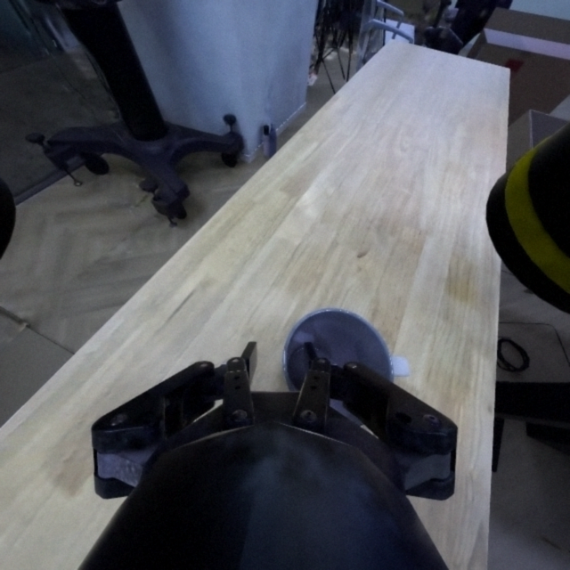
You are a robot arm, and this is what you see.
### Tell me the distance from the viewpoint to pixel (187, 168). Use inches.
57.2 inches

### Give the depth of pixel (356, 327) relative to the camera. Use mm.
174 millimeters

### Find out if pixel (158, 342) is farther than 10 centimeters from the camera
yep

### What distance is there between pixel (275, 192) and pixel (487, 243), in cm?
43.0 centimeters

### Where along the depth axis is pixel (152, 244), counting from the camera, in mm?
1146 millimeters

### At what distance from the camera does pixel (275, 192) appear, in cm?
40.5 centimeters

